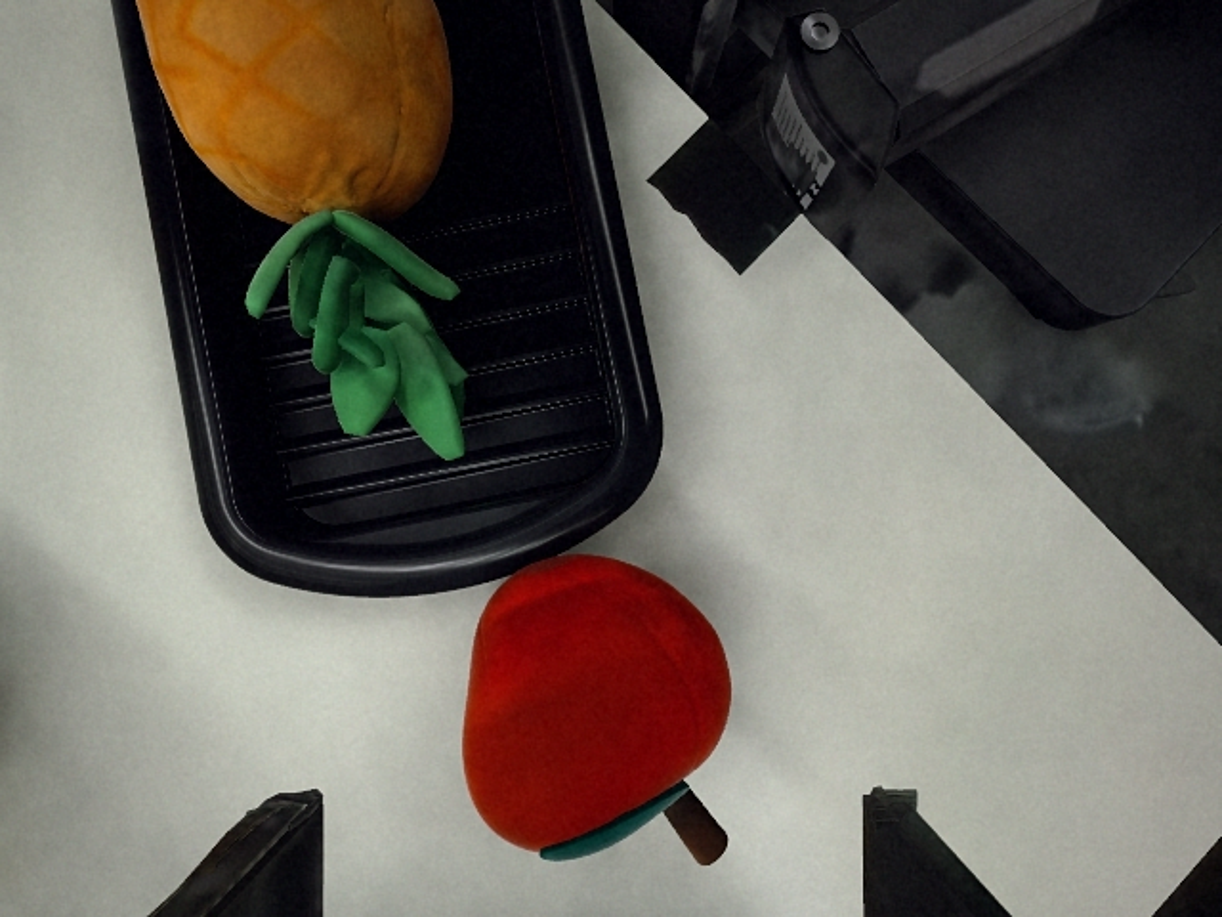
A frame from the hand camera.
How far should the jaws open to grab the red toy fruit @ 583,665 in inches? Just the number.
2.8
Could you tell me how far apart the orange toy @ 375,88 and the red toy fruit @ 583,665 really are in inches? Just the number.
6.4
